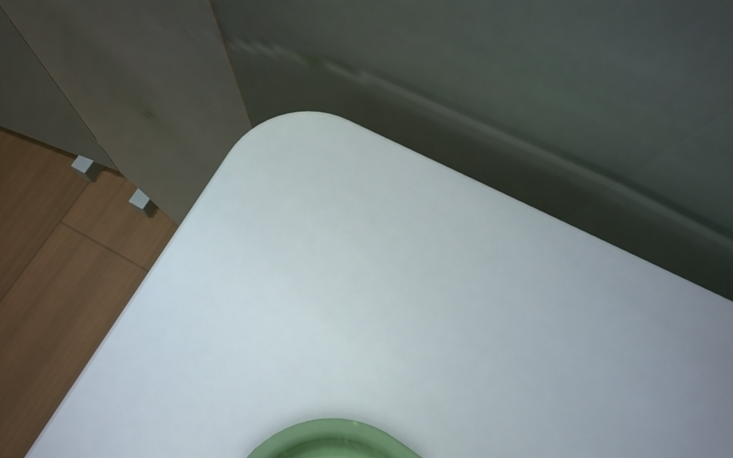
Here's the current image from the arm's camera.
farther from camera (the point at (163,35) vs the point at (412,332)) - The point at (163,35)
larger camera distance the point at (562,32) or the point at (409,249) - The point at (409,249)
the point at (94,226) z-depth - 112 cm
